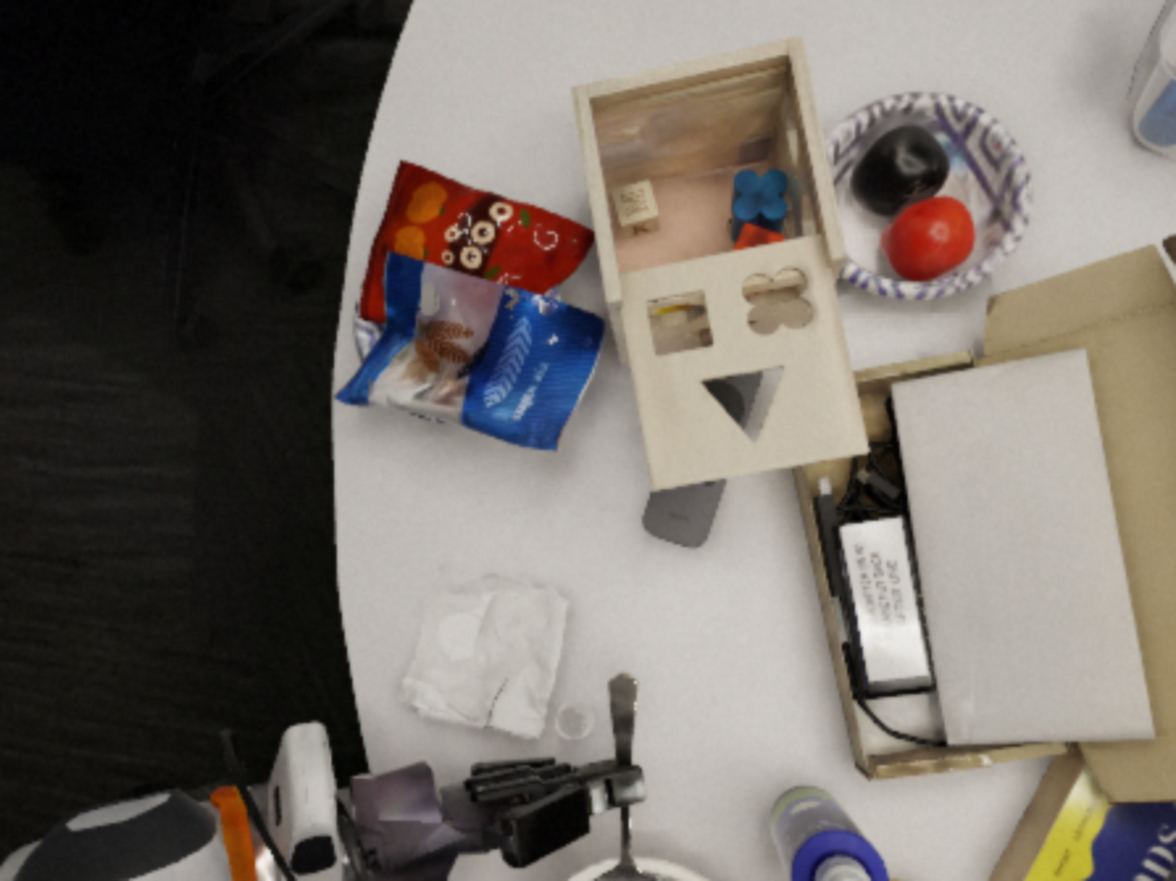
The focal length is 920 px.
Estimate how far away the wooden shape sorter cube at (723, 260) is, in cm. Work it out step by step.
Real size ≈ 25.2 cm
Edges: (687, 60), (762, 472)
Apparent size = sqrt((762 - 687)^2 + (472 - 60)^2) = 419 px
Distance from the camera = focal length * real size / apparent size = 920 * 25.2 / 419 = 55.3 cm
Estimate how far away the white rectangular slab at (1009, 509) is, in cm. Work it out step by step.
Real size ≈ 23.4 cm
Edges: (984, 365), (1051, 741)
Apparent size = sqrt((1051 - 984)^2 + (741 - 365)^2) = 382 px
Distance from the camera = focal length * real size / apparent size = 920 * 23.4 / 382 = 56.4 cm
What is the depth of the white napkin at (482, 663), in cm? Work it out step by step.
Real size ≈ 10.7 cm
Edges: (469, 725), (502, 576)
Apparent size = sqrt((502 - 469)^2 + (725 - 576)^2) = 153 px
Distance from the camera = focal length * real size / apparent size = 920 * 10.7 / 153 = 64.3 cm
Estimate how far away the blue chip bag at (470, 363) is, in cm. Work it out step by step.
Real size ≈ 10.2 cm
Edges: (453, 423), (494, 281)
Apparent size = sqrt((494 - 453)^2 + (423 - 281)^2) = 148 px
Distance from the camera = focal length * real size / apparent size = 920 * 10.2 / 148 = 63.4 cm
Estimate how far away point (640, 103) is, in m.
0.574
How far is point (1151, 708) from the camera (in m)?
0.545
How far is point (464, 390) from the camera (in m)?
0.600
